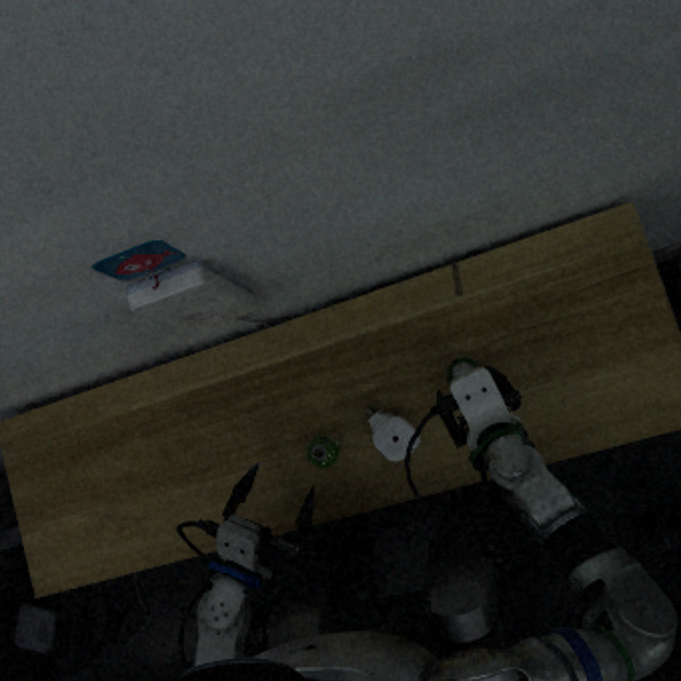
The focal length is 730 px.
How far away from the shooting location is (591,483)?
1.602 m

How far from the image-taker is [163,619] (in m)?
1.716

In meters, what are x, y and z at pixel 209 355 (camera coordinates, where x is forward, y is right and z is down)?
(1.085, -0.199, 0.024)

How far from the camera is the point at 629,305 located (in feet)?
3.282

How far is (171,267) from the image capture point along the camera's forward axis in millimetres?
732

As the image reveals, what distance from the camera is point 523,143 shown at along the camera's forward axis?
71.0 cm

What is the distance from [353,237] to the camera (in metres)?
0.826

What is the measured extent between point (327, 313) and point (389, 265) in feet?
0.404

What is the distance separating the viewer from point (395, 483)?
1021 mm

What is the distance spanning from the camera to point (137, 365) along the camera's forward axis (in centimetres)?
112.2

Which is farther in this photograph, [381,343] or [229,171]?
[381,343]

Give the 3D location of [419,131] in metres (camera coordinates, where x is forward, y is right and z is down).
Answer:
(0.608, 0.060, -0.164)

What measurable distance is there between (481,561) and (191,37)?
32.72 inches

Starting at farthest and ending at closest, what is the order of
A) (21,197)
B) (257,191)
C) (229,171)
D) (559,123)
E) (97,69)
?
(559,123), (257,191), (229,171), (21,197), (97,69)

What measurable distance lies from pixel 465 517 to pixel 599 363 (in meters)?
0.309

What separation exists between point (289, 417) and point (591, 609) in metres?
0.489

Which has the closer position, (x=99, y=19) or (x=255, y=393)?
(x=99, y=19)

